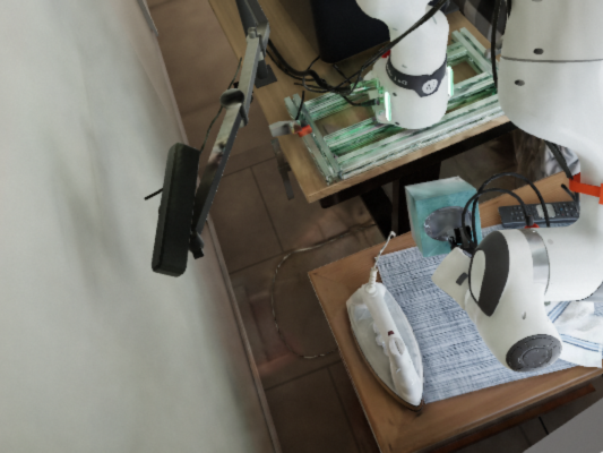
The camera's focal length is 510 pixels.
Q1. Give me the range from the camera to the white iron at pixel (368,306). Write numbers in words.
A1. ninety-six centimetres

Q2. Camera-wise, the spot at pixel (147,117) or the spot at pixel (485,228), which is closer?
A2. the spot at pixel (485,228)

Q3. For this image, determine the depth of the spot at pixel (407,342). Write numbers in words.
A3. ninety-nine centimetres

